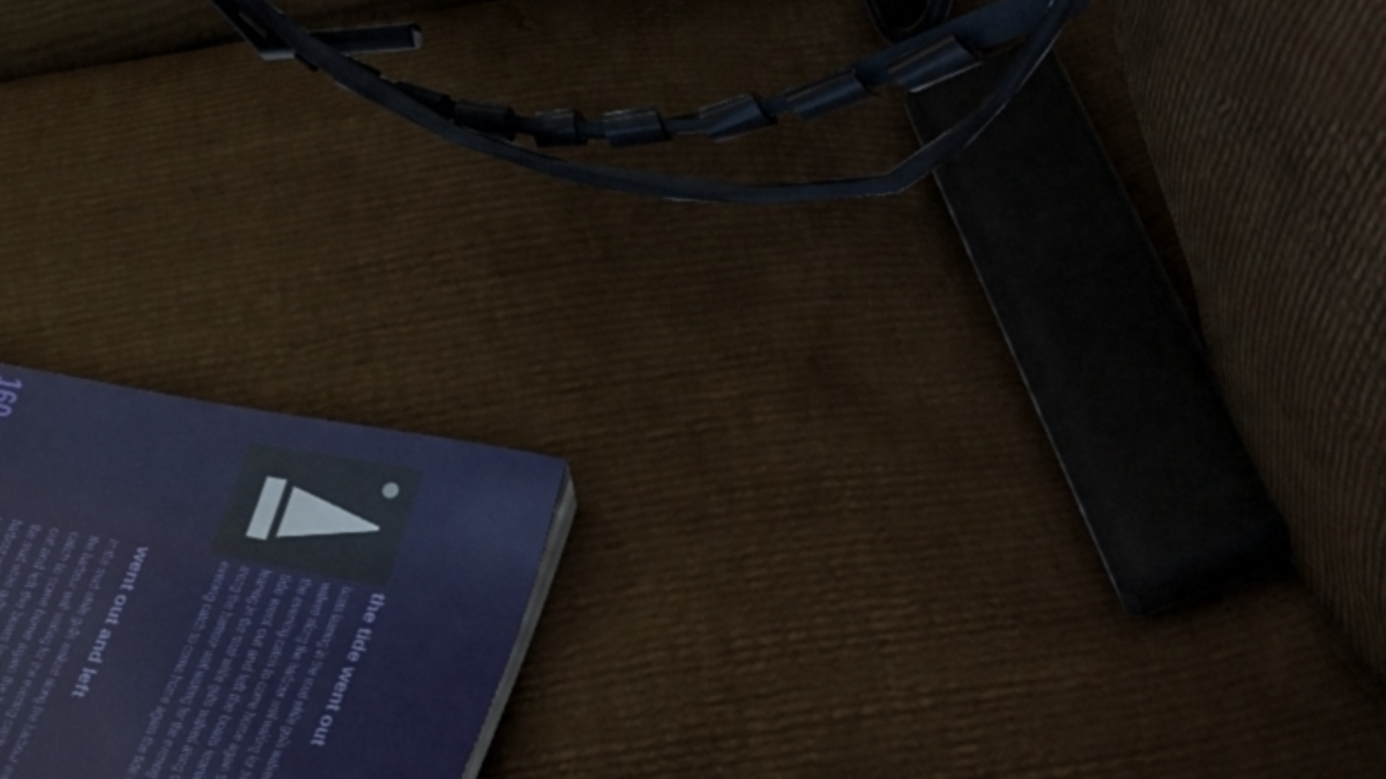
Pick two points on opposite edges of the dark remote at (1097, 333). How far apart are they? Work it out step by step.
Actual size ≈ 4.7 cm
Edges: (1019, 368), (1179, 298)
Apparent size = √((1179 − 1019)² + (368 − 298)²) = 175 px
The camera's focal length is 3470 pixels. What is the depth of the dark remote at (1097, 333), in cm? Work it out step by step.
Distance = focal length × actual size / apparent size = 3470 × 4.7 / 175 = 93.2 cm
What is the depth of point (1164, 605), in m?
0.894
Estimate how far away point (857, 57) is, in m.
1.057
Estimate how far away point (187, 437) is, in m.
0.943
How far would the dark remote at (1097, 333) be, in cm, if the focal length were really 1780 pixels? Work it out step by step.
Distance = focal length × actual size / apparent size = 1780 × 4.7 / 175 = 47.8 cm
